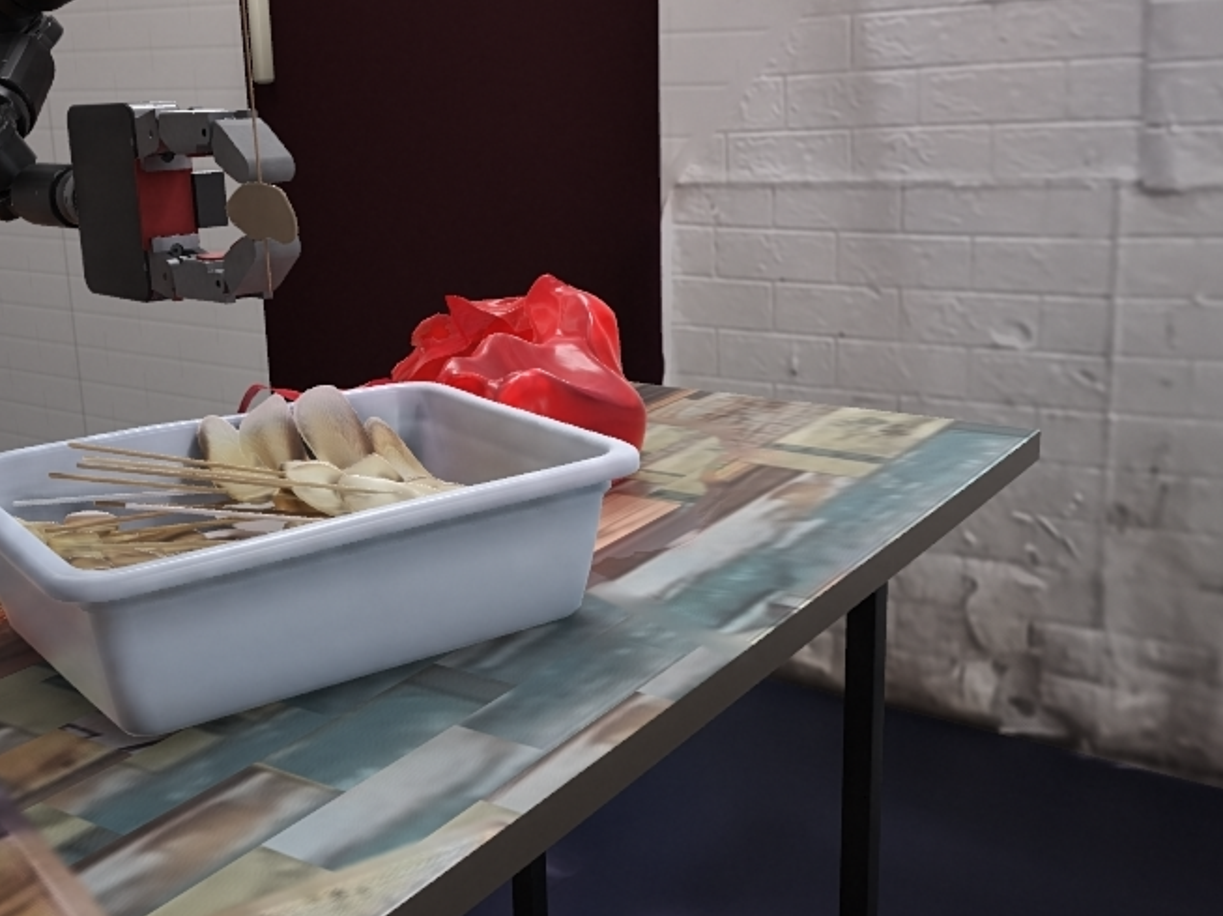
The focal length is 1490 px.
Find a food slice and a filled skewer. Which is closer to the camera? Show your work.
Food slice: at (268, 208), depth ≈ 95.6 cm
Filled skewer: at (374, 492), depth ≈ 81.0 cm
Compare the depths: 81.0 < 95.6
Closer: filled skewer
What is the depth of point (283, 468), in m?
0.851
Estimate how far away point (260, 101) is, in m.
2.772
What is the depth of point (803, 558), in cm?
89.8
